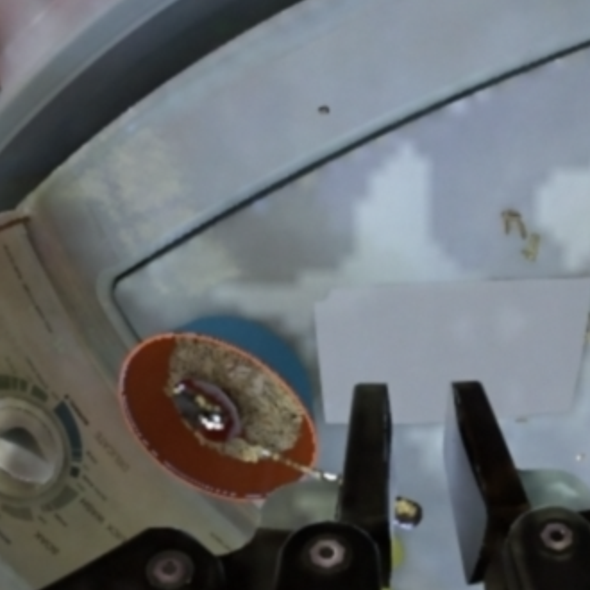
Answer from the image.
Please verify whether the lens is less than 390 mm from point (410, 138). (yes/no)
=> Yes
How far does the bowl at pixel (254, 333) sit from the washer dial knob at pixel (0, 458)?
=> 167 mm
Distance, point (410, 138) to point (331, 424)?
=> 186 mm
